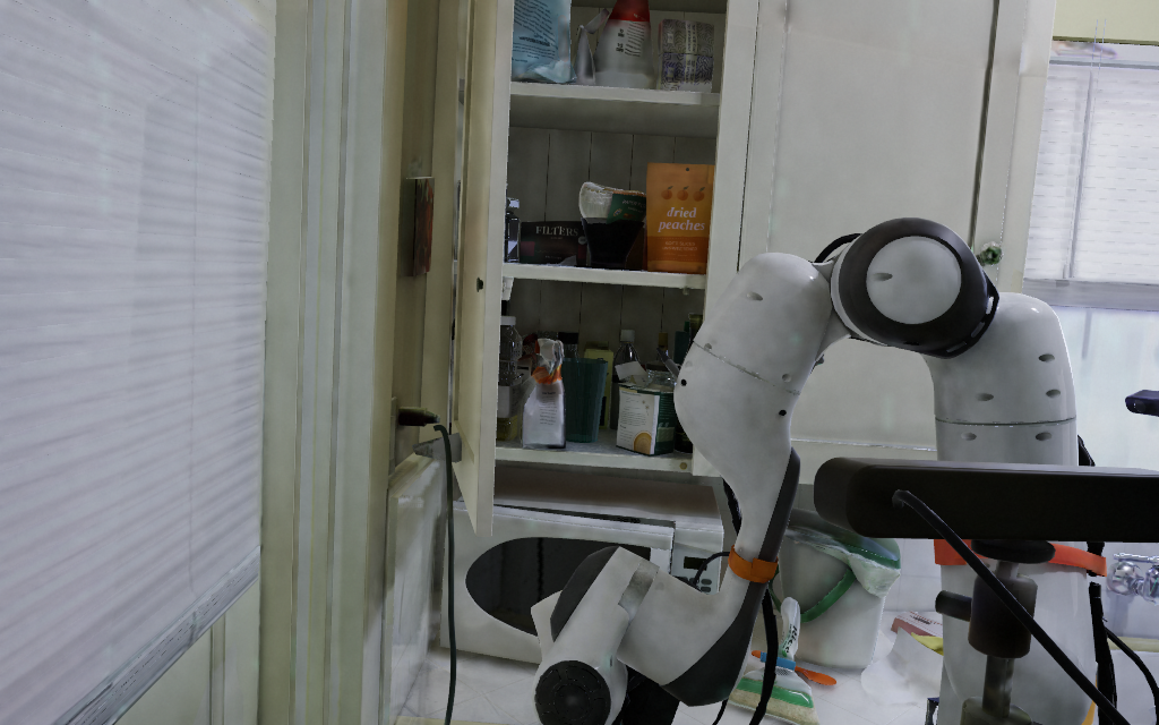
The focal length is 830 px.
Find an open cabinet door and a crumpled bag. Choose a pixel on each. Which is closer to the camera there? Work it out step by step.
Open cabinet door: at (495, 33), depth ≈ 90.4 cm
Crumpled bag: at (547, 406), depth ≈ 137.6 cm
Compare the depths: 90.4 < 137.6
Closer: open cabinet door
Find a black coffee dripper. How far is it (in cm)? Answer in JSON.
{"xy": [615, 254], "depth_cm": 142.2}
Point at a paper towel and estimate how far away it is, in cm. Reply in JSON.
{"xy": [904, 683], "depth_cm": 139.2}
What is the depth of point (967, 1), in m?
1.244
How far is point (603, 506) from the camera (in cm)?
140.4
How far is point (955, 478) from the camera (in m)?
0.335
